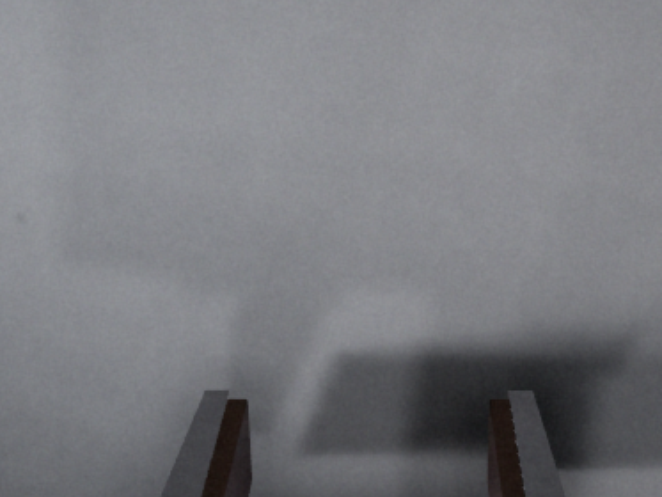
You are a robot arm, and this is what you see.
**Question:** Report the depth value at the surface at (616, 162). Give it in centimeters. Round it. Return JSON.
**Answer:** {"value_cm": 20}

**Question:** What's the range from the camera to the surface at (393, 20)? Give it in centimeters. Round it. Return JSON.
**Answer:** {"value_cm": 20}

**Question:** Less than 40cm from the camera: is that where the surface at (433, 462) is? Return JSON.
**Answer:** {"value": true}

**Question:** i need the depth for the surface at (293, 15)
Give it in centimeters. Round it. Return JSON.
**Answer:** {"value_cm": 20}

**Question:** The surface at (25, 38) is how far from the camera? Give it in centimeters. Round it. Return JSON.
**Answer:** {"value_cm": 21}

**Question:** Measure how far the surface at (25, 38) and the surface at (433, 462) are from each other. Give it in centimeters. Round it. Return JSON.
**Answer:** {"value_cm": 9}

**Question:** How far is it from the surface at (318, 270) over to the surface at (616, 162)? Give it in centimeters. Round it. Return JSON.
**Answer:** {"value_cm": 5}

